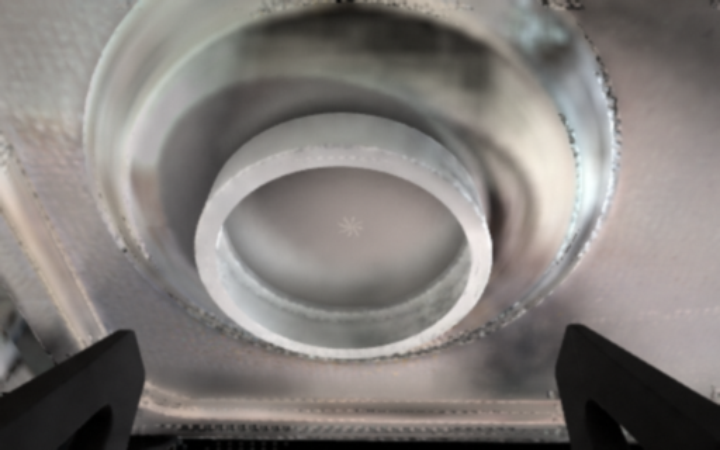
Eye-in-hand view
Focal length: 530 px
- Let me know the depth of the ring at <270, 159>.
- 10.9 centimetres.
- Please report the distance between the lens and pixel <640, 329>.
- 18.1 centimetres.
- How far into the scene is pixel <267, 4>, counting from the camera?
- 10.6 centimetres.
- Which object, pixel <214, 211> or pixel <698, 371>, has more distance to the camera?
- Pixel <698, 371>.
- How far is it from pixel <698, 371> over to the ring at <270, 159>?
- 18.2 centimetres.
